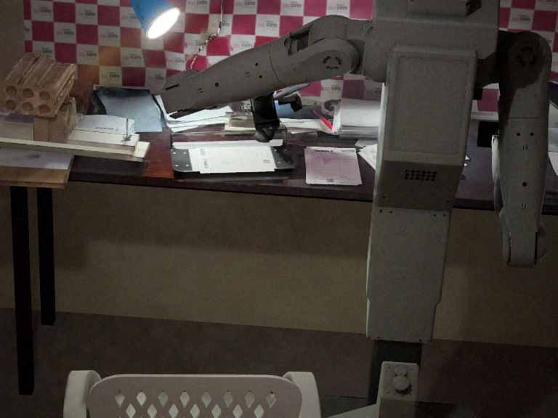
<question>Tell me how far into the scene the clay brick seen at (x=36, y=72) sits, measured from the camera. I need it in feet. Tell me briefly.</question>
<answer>14.1 feet.</answer>
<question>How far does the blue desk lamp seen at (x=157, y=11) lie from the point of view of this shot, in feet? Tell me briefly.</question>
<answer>About 14.5 feet from the camera.</answer>
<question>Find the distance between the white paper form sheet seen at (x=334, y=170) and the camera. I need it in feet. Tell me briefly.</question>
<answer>Around 14.5 feet.</answer>
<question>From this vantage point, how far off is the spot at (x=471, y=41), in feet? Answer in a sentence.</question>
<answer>The camera is 11.4 feet from the spot at (x=471, y=41).</answer>
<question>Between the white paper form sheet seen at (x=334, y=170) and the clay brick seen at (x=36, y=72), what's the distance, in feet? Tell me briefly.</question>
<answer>Close to 2.8 feet.</answer>
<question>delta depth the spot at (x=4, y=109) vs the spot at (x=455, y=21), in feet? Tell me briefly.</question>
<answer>By about 2.7 feet.</answer>
